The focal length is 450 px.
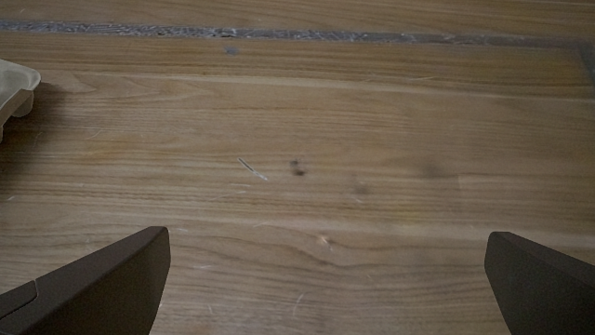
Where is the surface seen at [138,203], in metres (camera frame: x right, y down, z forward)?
(-0.147, 0.033, 0.418)

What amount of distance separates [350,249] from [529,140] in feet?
0.74

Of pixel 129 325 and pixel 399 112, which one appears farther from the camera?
pixel 399 112

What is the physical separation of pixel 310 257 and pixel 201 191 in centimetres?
12.1

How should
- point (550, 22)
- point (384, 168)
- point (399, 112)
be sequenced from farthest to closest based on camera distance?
point (550, 22), point (399, 112), point (384, 168)

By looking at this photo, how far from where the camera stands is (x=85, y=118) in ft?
1.56

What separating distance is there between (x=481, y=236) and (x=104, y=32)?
0.49 m

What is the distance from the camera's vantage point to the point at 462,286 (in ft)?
1.22

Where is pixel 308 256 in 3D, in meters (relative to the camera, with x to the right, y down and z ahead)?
(0.009, 0.076, 0.388)

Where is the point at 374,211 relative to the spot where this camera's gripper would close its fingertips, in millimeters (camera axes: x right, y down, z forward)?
(63, 20, 302)

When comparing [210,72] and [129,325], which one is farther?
[210,72]

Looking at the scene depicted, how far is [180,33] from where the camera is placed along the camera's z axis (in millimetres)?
554

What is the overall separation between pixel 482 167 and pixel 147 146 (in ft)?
1.09

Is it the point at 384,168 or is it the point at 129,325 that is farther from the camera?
the point at 384,168

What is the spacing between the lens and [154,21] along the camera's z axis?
56.6 centimetres

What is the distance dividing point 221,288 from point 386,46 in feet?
1.11

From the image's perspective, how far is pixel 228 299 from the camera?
367 millimetres

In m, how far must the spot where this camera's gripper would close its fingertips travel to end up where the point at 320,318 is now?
0.27

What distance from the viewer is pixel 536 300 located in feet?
0.29

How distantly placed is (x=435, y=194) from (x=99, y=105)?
0.36 m

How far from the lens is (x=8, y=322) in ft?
0.20

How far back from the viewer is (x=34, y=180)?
0.43m

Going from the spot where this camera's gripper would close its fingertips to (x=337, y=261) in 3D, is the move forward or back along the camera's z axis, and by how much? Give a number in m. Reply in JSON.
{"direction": "forward", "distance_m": 0.275}

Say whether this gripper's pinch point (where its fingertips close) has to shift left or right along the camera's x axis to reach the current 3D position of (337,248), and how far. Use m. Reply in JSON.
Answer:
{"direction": "right", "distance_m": 0.028}

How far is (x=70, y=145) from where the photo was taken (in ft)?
1.50

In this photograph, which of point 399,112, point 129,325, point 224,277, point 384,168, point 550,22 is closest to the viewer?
point 129,325

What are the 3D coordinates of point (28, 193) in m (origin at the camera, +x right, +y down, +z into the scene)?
(-0.253, 0.024, 0.425)
